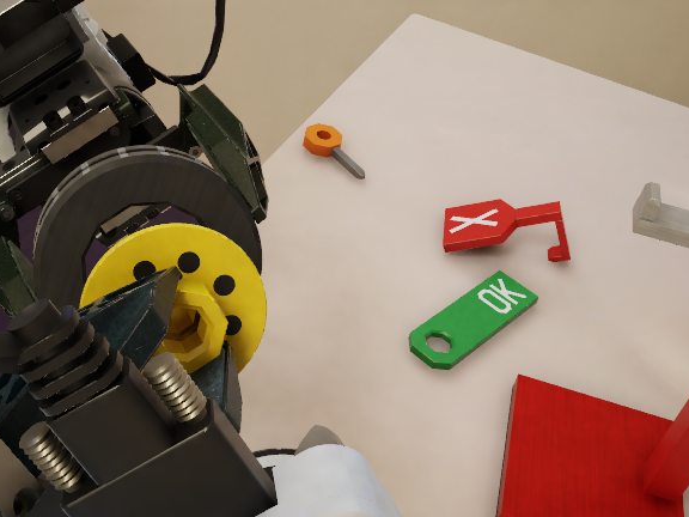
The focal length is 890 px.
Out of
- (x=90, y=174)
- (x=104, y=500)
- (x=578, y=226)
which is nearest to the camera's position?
(x=104, y=500)

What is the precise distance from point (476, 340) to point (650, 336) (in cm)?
10.1

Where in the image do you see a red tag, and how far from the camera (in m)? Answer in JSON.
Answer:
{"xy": [476, 223], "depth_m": 0.499}

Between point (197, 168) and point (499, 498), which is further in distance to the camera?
point (499, 498)

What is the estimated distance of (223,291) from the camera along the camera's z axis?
0.237 m

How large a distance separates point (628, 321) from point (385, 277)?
5.17 inches

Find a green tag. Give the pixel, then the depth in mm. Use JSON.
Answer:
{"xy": [513, 298], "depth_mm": 470}

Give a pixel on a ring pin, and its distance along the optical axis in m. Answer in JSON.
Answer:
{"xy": [323, 139], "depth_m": 0.545}

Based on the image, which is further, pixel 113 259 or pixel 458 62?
pixel 458 62

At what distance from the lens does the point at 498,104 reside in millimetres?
633

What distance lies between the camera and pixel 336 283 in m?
0.462

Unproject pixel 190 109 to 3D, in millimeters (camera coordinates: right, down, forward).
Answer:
(-58, -56, 333)

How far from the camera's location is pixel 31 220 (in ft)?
5.354

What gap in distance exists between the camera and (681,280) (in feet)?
1.693

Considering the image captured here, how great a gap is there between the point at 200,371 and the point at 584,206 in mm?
381

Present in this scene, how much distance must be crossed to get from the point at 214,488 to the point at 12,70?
0.851 feet

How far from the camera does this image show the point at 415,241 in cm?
50.0

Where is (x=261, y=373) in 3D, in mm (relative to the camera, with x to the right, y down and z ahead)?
(-38, 53, 407)

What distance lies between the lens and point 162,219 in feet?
5.579

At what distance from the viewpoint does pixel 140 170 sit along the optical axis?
0.877ft
